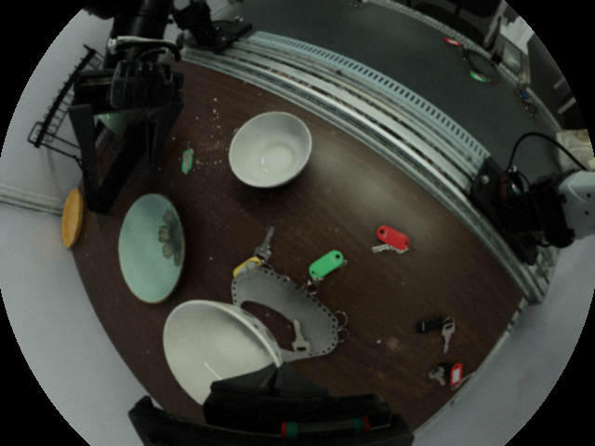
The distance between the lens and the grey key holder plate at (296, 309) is 10.5 inches.
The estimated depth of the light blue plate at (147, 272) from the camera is 12.4 inches.
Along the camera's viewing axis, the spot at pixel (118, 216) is 14.2 inches out.
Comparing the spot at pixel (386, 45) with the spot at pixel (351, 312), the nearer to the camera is the spot at pixel (351, 312).
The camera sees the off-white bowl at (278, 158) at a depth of 11.6 inches.
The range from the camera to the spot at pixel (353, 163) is 11.4 inches.
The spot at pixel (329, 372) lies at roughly 9.9 inches from the camera.
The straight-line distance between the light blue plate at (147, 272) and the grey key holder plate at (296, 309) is 11.2 inches.
